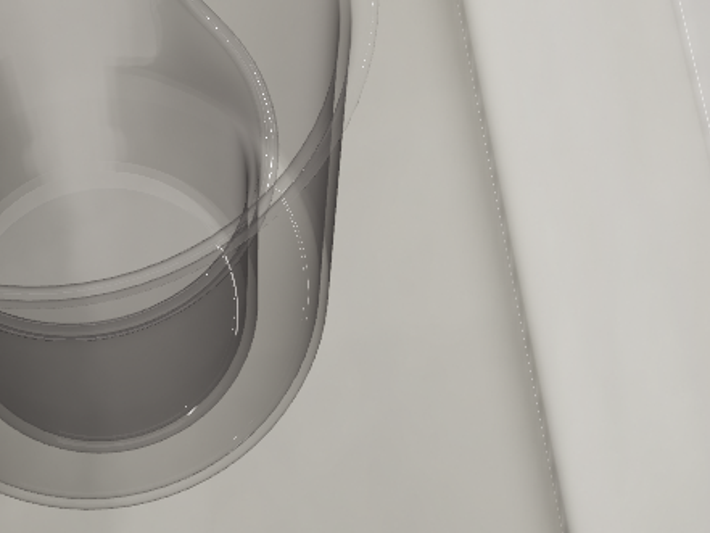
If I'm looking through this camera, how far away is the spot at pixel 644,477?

That's 27.5 cm.

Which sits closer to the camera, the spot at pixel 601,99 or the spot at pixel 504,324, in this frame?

The spot at pixel 601,99, by the look of it.

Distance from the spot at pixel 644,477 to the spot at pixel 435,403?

Close to 6.1 cm.

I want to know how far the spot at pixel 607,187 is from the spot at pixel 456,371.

6.6 cm

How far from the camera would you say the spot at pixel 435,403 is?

About 33.2 cm from the camera.

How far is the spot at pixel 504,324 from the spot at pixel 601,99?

7.1 cm

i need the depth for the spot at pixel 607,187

About 27.4 cm.

